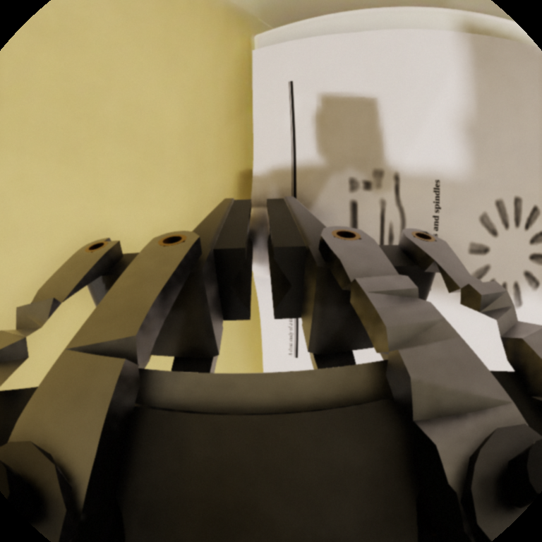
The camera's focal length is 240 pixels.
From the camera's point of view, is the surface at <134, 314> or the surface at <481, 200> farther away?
The surface at <481, 200>

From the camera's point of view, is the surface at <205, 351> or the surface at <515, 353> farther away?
The surface at <205, 351>

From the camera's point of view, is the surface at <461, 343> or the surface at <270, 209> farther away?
The surface at <270, 209>

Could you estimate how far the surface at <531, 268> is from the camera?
6.2 centimeters

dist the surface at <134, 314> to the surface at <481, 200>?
12.0 centimeters

